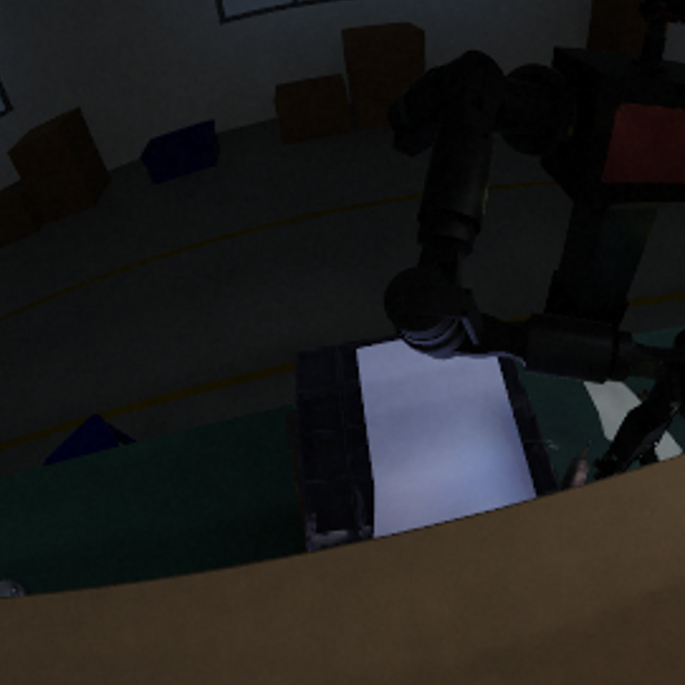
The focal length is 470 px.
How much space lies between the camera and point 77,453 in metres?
1.377

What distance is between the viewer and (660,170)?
714 mm

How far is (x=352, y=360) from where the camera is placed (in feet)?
2.595

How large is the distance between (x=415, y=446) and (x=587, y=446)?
38.8 cm

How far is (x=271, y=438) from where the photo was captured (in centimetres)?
93.6

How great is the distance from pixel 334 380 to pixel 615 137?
0.637 m

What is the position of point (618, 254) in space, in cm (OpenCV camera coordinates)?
(58.0, -21.3, 89.0)

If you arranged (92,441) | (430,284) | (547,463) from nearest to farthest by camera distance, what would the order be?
(430,284), (547,463), (92,441)

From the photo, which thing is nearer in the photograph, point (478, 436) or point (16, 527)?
point (478, 436)

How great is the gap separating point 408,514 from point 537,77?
70.8cm

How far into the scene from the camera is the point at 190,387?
2066 mm

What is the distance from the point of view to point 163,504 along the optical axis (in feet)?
2.874

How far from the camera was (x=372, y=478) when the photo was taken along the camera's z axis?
0.638 metres

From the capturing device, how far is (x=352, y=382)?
741 millimetres

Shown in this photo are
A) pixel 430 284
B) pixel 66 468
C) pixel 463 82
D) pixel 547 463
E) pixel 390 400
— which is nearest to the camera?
pixel 430 284

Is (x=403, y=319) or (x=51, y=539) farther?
(x=51, y=539)

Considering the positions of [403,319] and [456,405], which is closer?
[403,319]

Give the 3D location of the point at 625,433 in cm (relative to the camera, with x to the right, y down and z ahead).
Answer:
(40.0, 11.9, 57.7)

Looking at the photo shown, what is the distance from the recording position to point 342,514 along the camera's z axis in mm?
614

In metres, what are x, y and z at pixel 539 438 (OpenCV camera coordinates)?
(0.280, 0.133, 0.621)

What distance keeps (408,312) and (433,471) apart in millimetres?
278

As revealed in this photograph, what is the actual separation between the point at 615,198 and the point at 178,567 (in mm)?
1079

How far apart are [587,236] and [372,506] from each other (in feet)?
2.391
